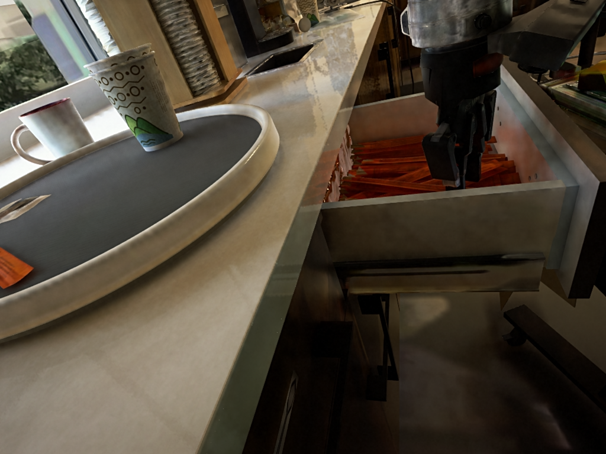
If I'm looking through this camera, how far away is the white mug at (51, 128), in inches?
The white mug at (51, 128) sits about 23.1 inches away.
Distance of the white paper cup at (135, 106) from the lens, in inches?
17.3 inches or so.
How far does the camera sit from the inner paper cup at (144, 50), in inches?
Looks like 16.7 inches.
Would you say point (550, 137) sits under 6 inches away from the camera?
no
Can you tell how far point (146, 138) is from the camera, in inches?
18.5 inches, roughly.
